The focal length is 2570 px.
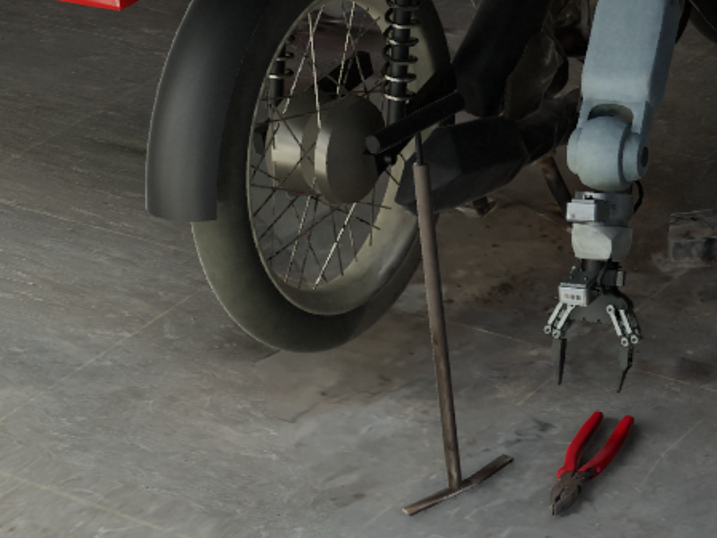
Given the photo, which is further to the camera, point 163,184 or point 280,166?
point 280,166

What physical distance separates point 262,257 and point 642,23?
568mm

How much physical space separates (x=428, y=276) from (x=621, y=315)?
0.27 metres

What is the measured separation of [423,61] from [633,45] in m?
0.41

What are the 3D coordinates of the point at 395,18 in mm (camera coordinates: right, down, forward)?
(48, -327, 3353)

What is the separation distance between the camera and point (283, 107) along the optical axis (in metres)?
3.41

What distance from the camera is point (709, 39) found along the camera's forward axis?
14.154ft

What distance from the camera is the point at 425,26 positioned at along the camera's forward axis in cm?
353.6

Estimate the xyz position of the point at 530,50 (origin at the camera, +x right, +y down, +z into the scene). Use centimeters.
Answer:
(24.1, -30.5, 359.3)

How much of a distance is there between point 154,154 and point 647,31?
64.1 cm

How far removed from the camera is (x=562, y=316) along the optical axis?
327.1 cm

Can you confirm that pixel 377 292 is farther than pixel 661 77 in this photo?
Yes

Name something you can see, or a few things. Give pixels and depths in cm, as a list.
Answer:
- red handled pliers [570,470]: 326.5 cm
- long thin dark rod [436,305]: 315.6 cm

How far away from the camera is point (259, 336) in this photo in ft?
11.03

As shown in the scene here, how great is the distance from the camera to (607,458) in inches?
129.36

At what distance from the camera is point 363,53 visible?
11.807ft

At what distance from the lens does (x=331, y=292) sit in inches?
136.95

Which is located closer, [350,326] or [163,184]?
[163,184]
